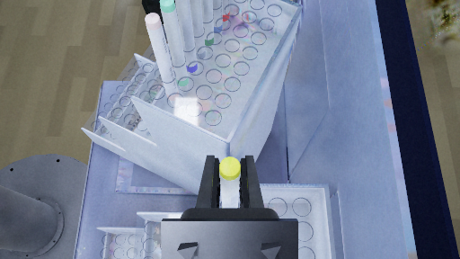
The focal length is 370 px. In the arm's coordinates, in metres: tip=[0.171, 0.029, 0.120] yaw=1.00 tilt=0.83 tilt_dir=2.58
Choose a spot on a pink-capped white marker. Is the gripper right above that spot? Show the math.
Pink-capped white marker: pixel (160, 45)
Spot straight below the gripper: (230, 204)
Error right in the picture: about -0.050 m
Error up in the picture: about 0.104 m
Picture right, in the arm's axes = (cos(yaw), sin(yaw)) = (cos(1.00), sin(1.00)) = (0.540, 0.841)
Picture up, in the arm's axes = (-sin(yaw), cos(yaw)) = (-0.841, 0.540)
Move = error right * picture right + error up * picture up = -0.050 * (0.540, 0.841) + 0.104 * (-0.841, 0.540) = (-0.114, 0.014) m
Goal = tip + move = (0.171, 0.029) + (-0.114, 0.014) = (0.057, 0.043) m
Distance to move = sqrt((-0.114)^2 + 0.014^2) = 0.115 m
Lined up (within 0.02 m)? 0.115 >= 0.02, so no
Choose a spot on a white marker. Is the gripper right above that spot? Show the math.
White marker: pixel (176, 38)
Spot straight below the gripper: (230, 204)
Error right in the picture: about -0.041 m
Error up in the picture: about 0.120 m
Picture right, in the arm's axes = (cos(yaw), sin(yaw)) = (cos(1.00), sin(1.00)) = (0.540, 0.841)
Picture up, in the arm's axes = (-sin(yaw), cos(yaw)) = (-0.841, 0.540)
Move = error right * picture right + error up * picture up = -0.041 * (0.540, 0.841) + 0.120 * (-0.841, 0.540) = (-0.123, 0.030) m
Goal = tip + move = (0.171, 0.029) + (-0.123, 0.030) = (0.048, 0.059) m
Distance to move = sqrt((-0.123)^2 + 0.030^2) = 0.127 m
Lined up (within 0.02 m)? 0.127 >= 0.02, so no
